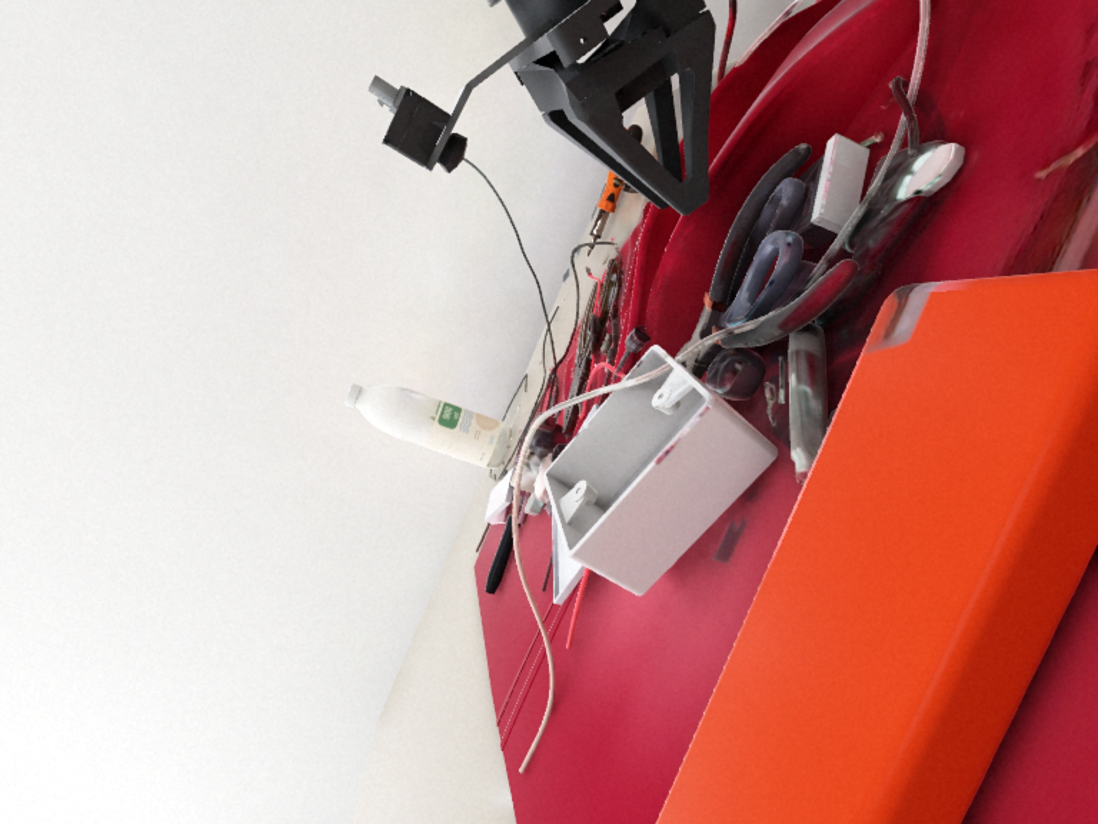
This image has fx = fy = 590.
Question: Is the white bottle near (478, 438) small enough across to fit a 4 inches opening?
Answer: Yes

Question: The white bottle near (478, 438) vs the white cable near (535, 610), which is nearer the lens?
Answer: white cable

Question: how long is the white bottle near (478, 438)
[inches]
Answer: 10.4

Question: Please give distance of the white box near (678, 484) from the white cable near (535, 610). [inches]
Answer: 6.7

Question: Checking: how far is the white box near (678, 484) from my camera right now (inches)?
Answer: 10.1

